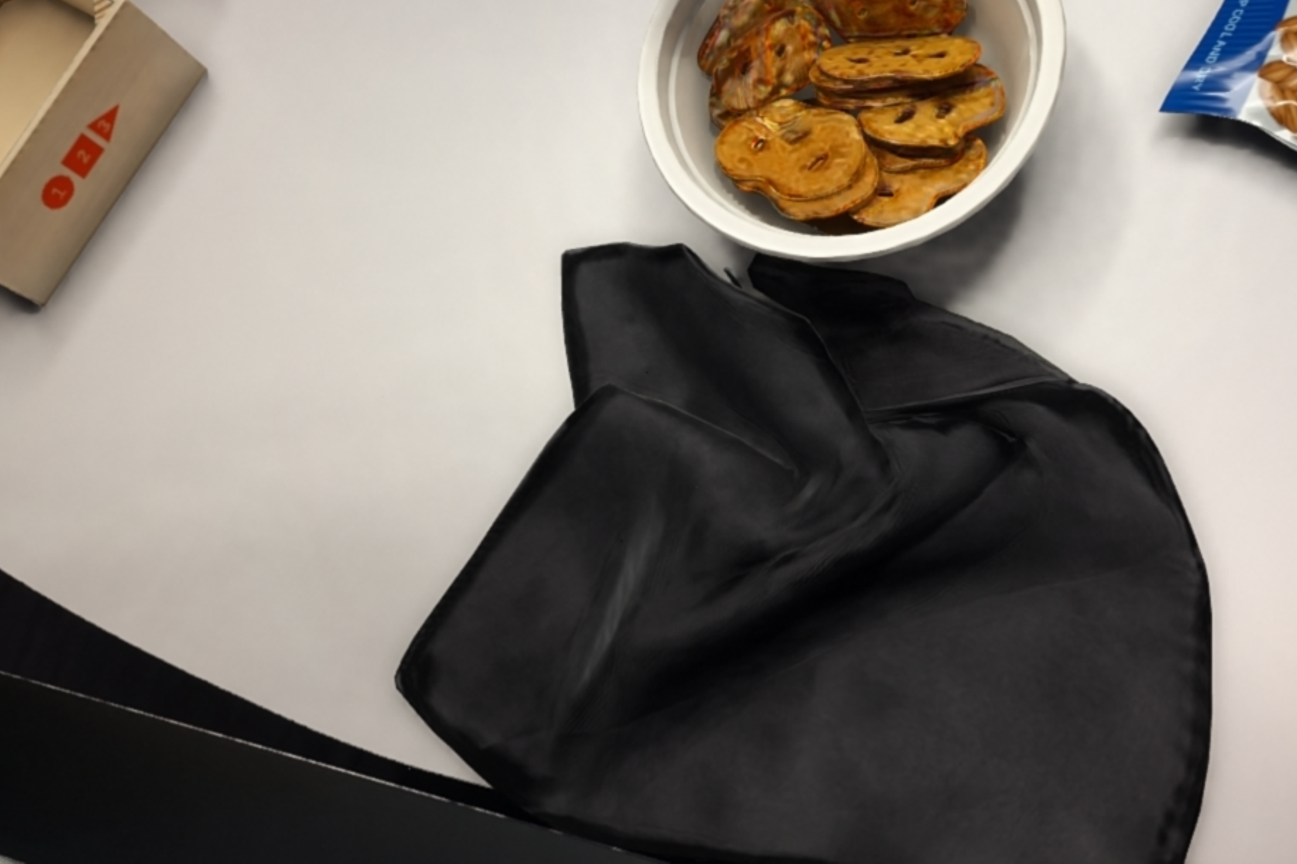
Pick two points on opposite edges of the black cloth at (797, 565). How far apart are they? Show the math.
Physical size ≈ 26.5 cm
Endpoints: (489, 528), (1212, 615)
Size in pixels = √((1212 − 489)² + (615 − 528)²) = 728 px
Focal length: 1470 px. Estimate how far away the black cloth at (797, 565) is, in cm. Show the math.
Distance = focal length × physical size / size in pixels = 1470 × 26.5 / 728 = 53.5 cm
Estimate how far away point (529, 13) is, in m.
0.640
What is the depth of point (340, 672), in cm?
57.0
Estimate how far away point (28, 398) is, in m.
0.647
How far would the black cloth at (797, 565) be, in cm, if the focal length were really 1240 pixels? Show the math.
Distance = focal length × physical size / size in pixels = 1240 × 26.5 / 728 = 45.1 cm
